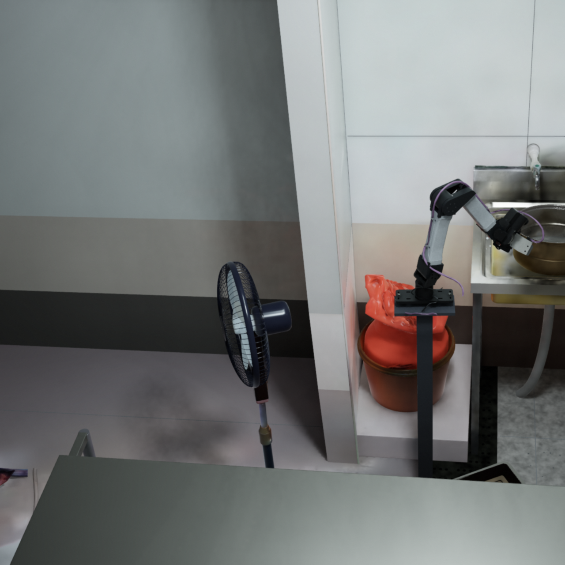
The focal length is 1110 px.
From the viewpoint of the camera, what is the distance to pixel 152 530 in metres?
3.292

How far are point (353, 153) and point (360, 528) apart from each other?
1.748m

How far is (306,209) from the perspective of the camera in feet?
12.707

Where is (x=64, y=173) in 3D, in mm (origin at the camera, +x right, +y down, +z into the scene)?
(-934, -466, 4763)

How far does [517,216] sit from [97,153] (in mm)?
1815

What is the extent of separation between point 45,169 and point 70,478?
171.7 centimetres

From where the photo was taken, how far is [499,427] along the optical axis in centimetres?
468.6

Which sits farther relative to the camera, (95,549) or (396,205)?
(396,205)

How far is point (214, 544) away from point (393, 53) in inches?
78.00

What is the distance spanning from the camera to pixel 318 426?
4.784 metres

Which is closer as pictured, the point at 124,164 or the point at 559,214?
the point at 559,214

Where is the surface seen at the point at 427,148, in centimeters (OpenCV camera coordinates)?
(57.5, -52.8, 440.4)

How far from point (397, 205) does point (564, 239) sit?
70.3cm

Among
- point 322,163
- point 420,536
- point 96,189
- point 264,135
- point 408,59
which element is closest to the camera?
point 420,536

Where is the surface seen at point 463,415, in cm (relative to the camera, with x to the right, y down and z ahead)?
(74.7, 54.7, 458.9)

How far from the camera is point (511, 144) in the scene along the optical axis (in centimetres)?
433.2

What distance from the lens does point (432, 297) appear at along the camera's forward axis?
387.4 cm

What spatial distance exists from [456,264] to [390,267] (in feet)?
0.912

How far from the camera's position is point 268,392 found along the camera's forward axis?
4987 millimetres

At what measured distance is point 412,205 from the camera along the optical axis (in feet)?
14.996

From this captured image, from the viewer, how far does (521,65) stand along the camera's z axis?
4.131 meters

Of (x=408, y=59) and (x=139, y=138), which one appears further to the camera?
(x=139, y=138)

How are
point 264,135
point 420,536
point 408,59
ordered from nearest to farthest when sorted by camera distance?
point 420,536, point 408,59, point 264,135
